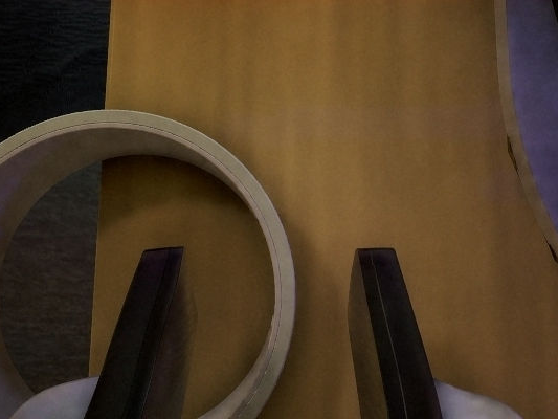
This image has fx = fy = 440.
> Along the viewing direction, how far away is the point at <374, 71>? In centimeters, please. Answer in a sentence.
The range from the camera to the point at <374, 71> is 13.0 cm.
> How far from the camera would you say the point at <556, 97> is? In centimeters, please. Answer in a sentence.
Seen from the camera, the point at <556, 97> lies at a depth of 12.3 cm.
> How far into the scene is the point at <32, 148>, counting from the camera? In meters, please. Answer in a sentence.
Looking through the camera, the point at <32, 148> is about 0.102 m away.
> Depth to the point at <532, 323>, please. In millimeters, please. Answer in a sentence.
The camera is separated from the point at <532, 323> by 122 mm.
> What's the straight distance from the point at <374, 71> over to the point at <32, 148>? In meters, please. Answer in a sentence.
The point at <374, 71> and the point at <32, 148> sit about 0.094 m from each other.
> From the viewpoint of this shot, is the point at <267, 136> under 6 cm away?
no
